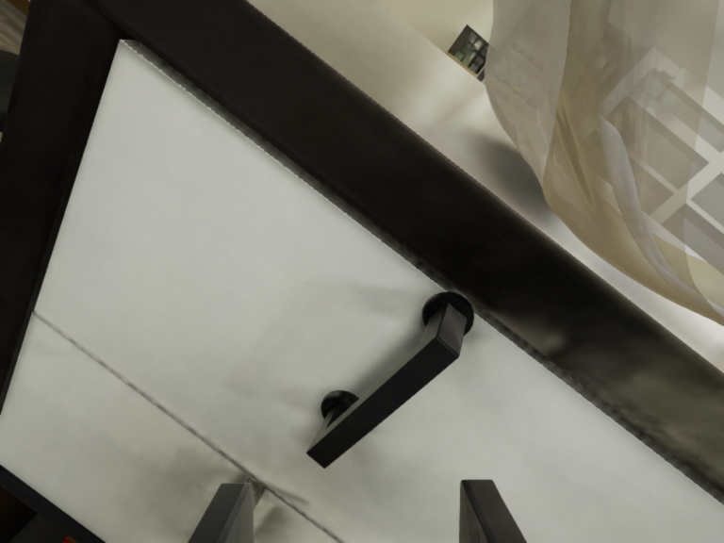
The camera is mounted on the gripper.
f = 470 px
Prompt: Note to self: check how much farther the spot at pixel x=103, y=436 is from the camera than the spot at pixel x=387, y=218. (Unit: cm) Leave out the unit.
Response: 11.8

Prompt: Tell which is farther away: the spot at pixel x=305, y=71 or the spot at pixel x=70, y=533.
Response: spot at pixel x=70, y=533

Prompt: I want the one farther from the camera, the spot at pixel x=153, y=436 or the spot at pixel x=211, y=308.
Response: spot at pixel x=153, y=436

